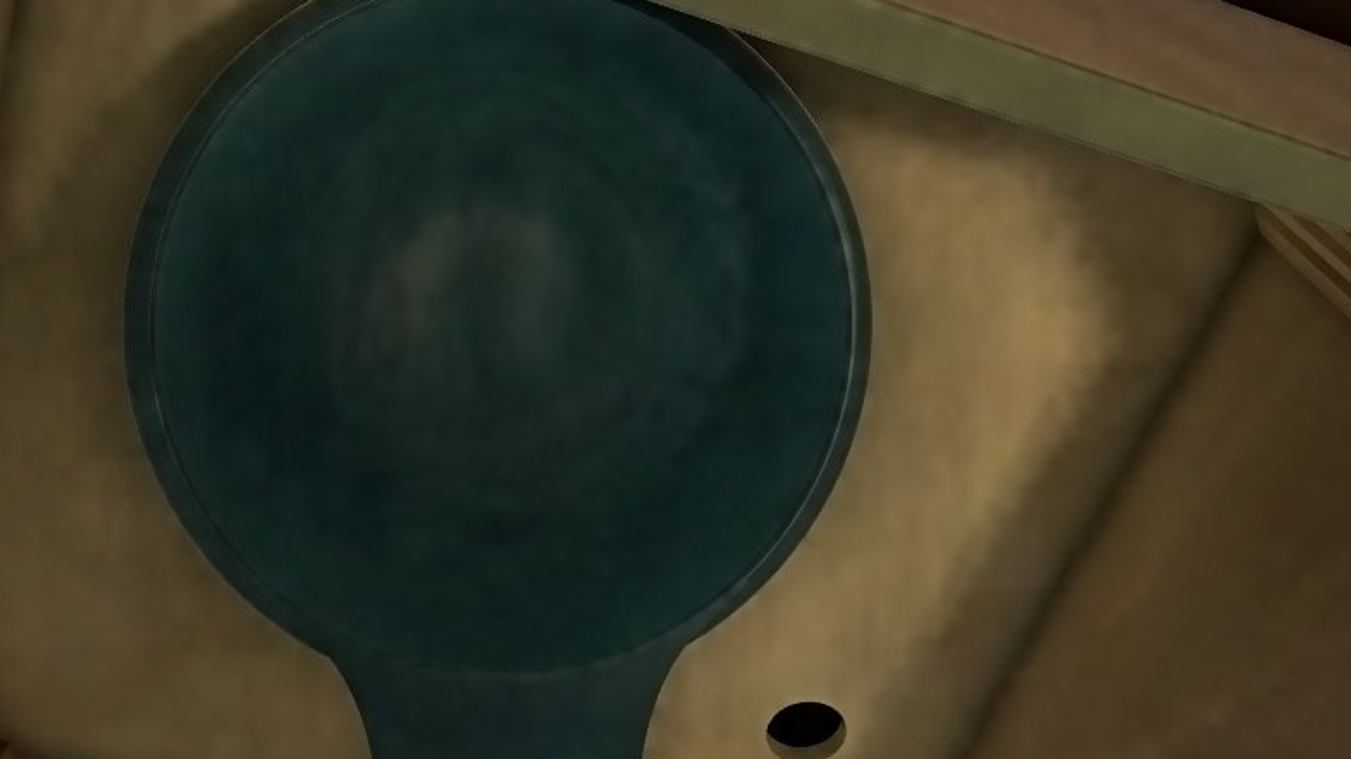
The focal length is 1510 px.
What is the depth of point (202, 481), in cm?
12.3
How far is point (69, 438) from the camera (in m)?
0.163
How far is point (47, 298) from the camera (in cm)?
15.5
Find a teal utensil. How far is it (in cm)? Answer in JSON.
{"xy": [625, 269], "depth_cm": 14.9}
